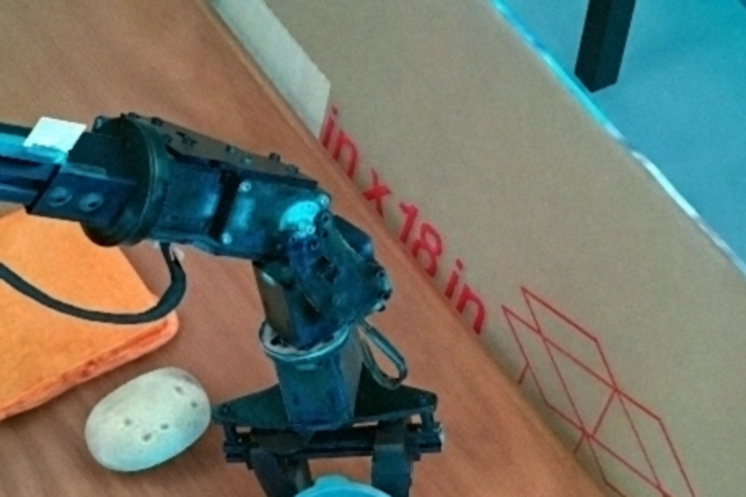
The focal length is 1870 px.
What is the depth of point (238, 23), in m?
1.055
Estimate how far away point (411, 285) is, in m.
0.955
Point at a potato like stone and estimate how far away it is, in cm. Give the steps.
Pixel: (149, 406)
Endpoints: (89, 450), (205, 392)
Size in pixels = √((205 − 89)² + (450 − 392)²) = 130 px
True size ≈ 5.9 cm
Depth = focal length × true size ÷ size in pixels = 1870 × 5.9 ÷ 130 = 84.9 cm
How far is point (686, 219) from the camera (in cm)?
78.8
